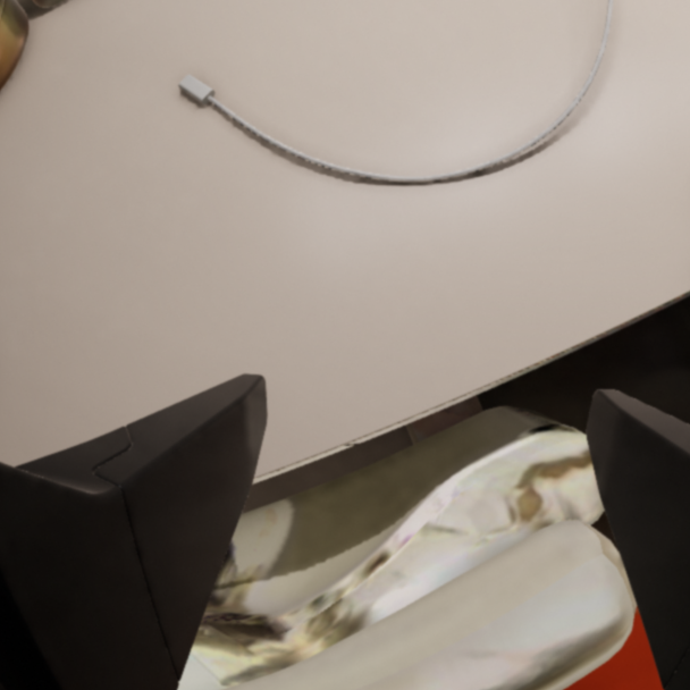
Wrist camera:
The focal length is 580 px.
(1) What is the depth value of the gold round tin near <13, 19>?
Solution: 31.7 centimetres
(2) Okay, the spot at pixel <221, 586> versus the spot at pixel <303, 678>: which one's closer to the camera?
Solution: The spot at pixel <303, 678>
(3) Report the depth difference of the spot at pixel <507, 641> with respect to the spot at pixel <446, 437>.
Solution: -16.9 centimetres
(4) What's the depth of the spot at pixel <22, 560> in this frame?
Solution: 4.3 centimetres
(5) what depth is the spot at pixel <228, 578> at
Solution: 37.1 centimetres
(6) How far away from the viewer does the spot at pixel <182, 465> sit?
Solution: 7.3 centimetres
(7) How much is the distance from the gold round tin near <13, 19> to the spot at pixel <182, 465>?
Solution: 40.6 centimetres
